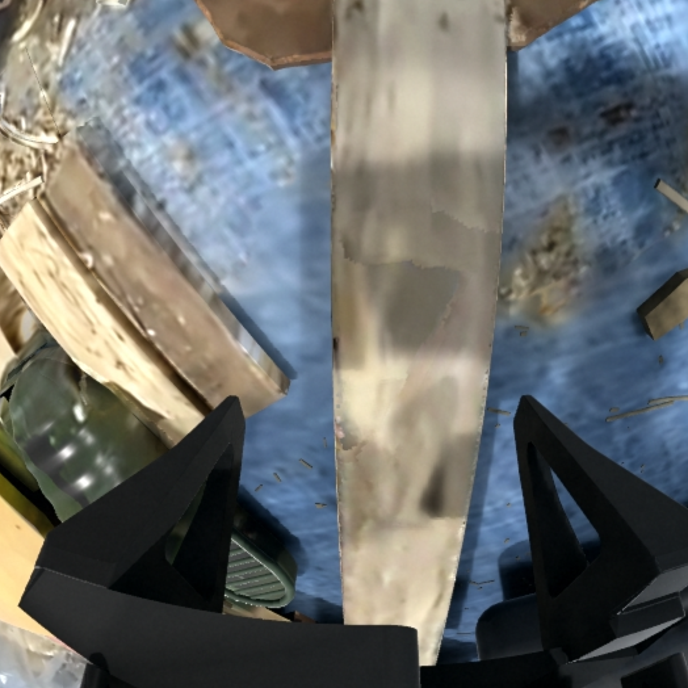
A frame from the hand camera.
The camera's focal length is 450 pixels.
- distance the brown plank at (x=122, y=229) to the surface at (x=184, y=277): 1.6 inches.
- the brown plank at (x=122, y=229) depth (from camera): 7.9 inches.
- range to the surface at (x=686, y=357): 9.1 inches.
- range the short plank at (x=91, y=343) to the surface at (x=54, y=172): 3.8 inches.
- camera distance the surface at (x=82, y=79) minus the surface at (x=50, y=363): -2.3 inches.
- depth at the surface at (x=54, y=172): 7.4 inches.
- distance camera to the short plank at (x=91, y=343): 9.0 inches.
